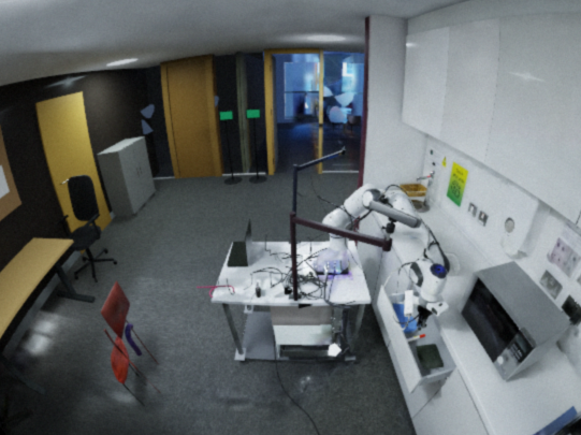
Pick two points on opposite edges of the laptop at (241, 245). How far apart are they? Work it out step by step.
Actual size ≈ 33.3 cm
Opposite edges: (236, 267), (249, 219)
Apparent size = √((249 − 236)² + (267 − 219)²) = 50 px
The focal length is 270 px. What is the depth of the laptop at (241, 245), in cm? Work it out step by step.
Depth = focal length × actual size / apparent size = 270 × 33.3 / 50 = 179.8 cm
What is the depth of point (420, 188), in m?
2.36
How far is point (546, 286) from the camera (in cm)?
94.4
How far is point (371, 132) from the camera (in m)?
2.10
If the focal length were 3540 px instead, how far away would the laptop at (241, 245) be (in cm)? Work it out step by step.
Depth = focal length × actual size / apparent size = 3540 × 33.3 / 50 = 2357.6 cm
